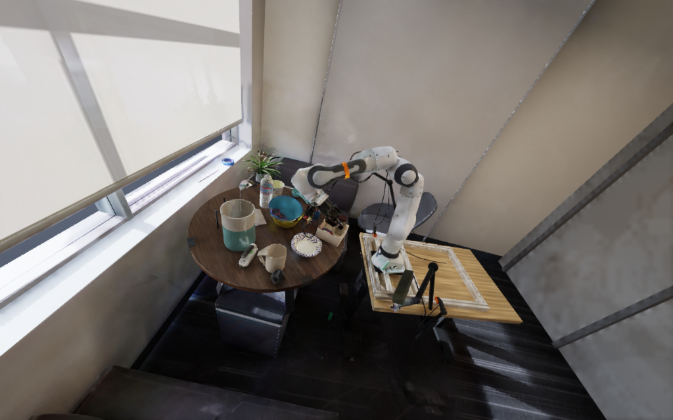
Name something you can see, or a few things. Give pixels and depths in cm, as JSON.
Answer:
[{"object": "patterned paper bowl", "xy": [297, 245], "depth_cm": 102.0}, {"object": "pot plant", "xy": [259, 172], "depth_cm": 213.5}, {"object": "water bottle", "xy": [267, 193], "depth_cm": 112.0}, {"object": "blue bowl", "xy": [292, 211], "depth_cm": 116.1}, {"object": "beige pitcher", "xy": [272, 252], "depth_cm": 89.3}]

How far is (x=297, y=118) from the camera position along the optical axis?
2155mm

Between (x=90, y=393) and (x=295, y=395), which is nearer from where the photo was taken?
(x=90, y=393)

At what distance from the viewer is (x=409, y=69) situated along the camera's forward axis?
182.5cm

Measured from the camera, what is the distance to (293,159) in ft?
7.904

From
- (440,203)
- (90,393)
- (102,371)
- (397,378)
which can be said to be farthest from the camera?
(440,203)

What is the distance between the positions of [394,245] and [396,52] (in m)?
1.650

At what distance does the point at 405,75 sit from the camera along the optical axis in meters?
1.852

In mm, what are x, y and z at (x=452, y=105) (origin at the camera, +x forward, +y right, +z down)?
(1956, 1091, -979)

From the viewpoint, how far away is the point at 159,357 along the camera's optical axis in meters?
1.343

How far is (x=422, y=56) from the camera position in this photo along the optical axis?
176.4 cm

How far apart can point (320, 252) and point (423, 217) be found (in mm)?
1598

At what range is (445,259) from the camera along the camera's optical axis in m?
1.611

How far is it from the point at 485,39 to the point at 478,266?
5.951 ft

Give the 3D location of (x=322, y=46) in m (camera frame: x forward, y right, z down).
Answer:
(1.792, -0.122, -1.407)

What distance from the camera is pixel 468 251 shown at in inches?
69.47

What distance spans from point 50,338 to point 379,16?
259.6cm

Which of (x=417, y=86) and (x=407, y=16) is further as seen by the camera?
(x=417, y=86)
